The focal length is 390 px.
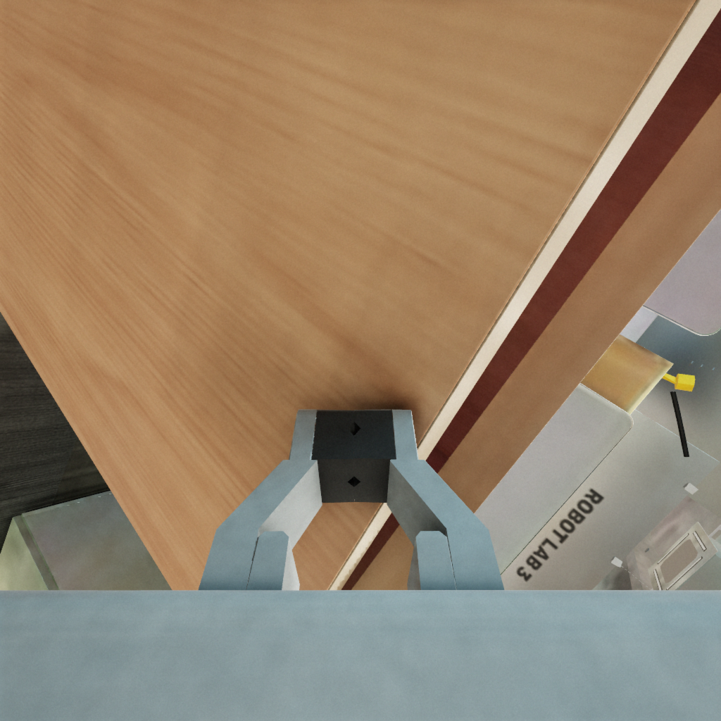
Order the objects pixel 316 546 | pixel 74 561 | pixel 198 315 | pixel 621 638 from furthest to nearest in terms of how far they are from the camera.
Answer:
pixel 74 561 → pixel 198 315 → pixel 316 546 → pixel 621 638

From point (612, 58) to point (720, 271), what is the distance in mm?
1188

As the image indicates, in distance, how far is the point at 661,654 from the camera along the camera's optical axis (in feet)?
0.168

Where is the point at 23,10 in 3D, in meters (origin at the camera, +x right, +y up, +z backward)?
(-0.187, 0.195, -0.218)

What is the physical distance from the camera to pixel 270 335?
0.137 metres

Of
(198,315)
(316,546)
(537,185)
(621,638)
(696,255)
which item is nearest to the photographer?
(621,638)

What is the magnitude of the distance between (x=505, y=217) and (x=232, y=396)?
0.119 metres

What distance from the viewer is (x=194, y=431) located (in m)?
0.179

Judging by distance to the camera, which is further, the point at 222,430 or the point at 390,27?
the point at 222,430

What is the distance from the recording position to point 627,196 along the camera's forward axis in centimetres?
44.4

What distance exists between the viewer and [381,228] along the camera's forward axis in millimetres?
104

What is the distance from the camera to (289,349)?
13.2 cm

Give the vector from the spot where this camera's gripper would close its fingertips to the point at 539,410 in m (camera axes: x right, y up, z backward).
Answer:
(0.059, 0.001, -0.018)

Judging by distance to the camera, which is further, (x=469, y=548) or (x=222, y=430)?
(x=222, y=430)

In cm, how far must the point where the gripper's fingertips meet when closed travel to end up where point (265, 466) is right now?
6.1

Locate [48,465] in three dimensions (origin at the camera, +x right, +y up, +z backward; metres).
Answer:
(-0.849, -0.285, -1.069)

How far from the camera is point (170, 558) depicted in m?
0.218

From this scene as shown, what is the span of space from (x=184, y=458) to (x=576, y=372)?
172mm

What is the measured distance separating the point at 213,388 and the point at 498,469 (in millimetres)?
115

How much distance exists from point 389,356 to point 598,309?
65mm

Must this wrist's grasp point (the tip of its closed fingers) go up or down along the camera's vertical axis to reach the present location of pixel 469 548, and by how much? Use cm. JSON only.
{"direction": "down", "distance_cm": 1.7}

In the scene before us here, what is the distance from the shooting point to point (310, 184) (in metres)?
0.116

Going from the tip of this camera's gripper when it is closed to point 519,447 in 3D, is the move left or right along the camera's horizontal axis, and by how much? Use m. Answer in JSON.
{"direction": "right", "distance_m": 0.053}

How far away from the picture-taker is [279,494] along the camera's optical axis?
79 mm

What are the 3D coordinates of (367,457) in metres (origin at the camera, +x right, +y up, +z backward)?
(0.001, -0.022, -0.087)

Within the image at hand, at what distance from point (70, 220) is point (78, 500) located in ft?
4.209

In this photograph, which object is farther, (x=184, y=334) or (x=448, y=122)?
(x=184, y=334)
